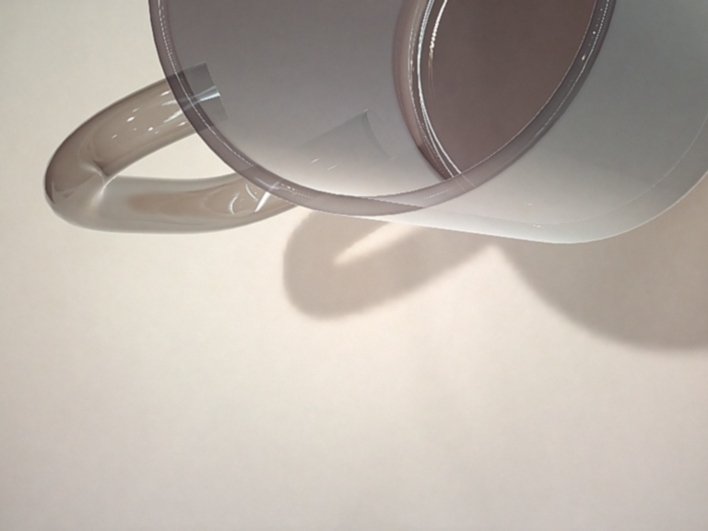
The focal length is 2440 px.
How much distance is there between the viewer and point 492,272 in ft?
1.462

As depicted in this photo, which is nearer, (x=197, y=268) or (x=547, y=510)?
(x=547, y=510)

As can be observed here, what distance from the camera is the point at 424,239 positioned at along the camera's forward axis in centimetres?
45.2

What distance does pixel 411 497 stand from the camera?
44.8 cm

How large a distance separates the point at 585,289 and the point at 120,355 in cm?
9.6

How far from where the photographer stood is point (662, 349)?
43.2cm

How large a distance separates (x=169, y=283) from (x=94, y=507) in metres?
0.046

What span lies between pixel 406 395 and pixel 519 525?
1.28 inches

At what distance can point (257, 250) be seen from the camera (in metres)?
0.465

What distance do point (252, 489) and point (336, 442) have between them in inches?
0.76

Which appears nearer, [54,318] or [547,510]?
[547,510]

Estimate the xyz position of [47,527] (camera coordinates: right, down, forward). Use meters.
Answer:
(-0.060, 0.051, 0.478)

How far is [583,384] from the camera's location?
1.434 ft

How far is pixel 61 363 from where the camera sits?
0.480 m

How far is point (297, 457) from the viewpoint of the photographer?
458 mm

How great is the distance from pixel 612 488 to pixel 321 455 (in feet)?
0.187

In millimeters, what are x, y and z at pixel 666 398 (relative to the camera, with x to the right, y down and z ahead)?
(55, 24, 431)

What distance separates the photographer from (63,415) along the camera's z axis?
47.9 centimetres

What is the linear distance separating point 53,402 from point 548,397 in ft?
0.337

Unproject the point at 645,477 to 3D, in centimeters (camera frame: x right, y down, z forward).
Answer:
(5.2, 3.8, 43.1)
